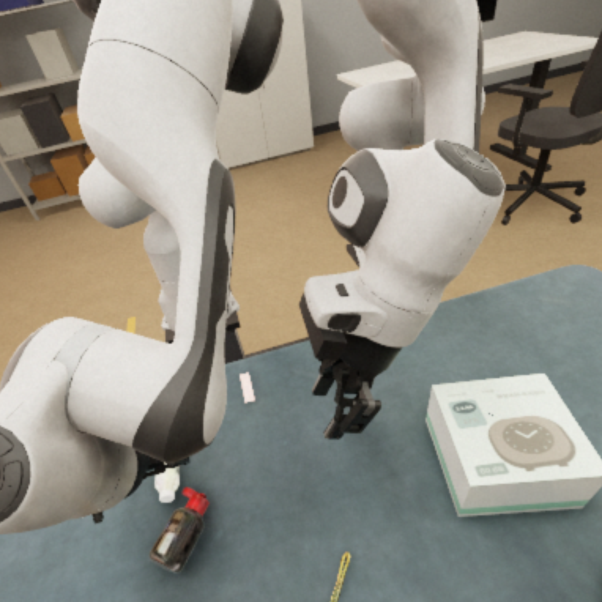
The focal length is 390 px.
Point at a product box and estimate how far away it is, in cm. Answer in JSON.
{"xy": [519, 429], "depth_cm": 51.7}
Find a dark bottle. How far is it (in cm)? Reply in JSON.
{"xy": [185, 539], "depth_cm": 52.7}
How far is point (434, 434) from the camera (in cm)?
60.9
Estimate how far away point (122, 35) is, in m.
0.284
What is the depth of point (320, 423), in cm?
67.8
